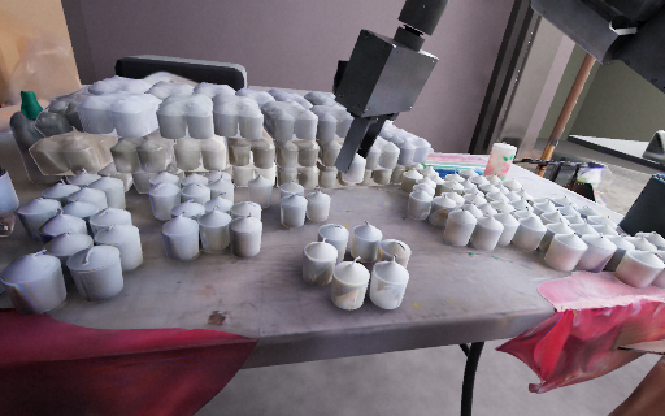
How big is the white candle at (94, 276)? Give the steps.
Actual size ≈ 5.2 cm
Edge pixels: (91, 247), (98, 301)
Apparent size = √((98 − 91)² + (301 − 247)²) = 54 px
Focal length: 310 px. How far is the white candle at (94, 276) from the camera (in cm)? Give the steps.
Depth = focal length × actual size ÷ apparent size = 310 × 5.2 ÷ 54 = 29.9 cm
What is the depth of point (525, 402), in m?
1.08
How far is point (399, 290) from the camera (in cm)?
31.2
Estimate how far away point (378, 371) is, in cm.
113.1
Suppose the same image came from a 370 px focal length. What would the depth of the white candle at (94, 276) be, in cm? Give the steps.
Depth = focal length × actual size ÷ apparent size = 370 × 5.2 ÷ 54 = 35.6 cm
